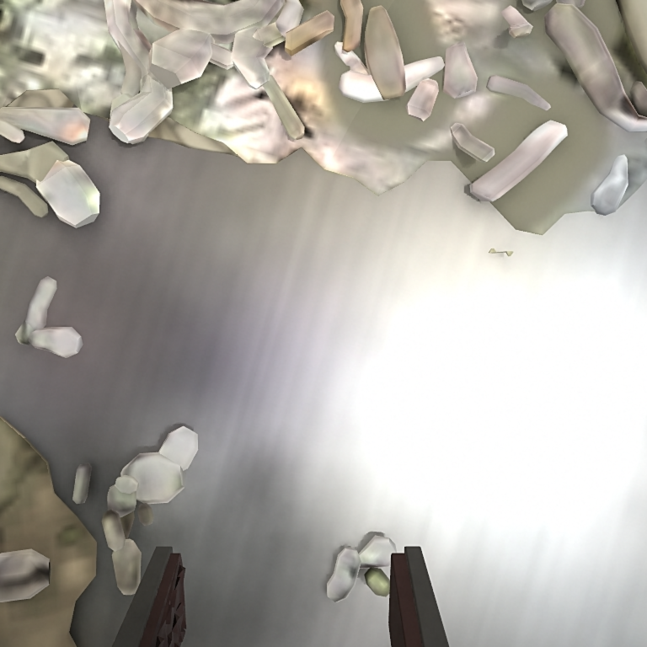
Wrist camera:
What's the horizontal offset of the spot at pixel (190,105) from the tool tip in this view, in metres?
0.042 meters left.
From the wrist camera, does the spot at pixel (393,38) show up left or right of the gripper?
Right.
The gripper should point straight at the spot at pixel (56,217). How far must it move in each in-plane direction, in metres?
0.091 meters left, then 0.061 meters up.
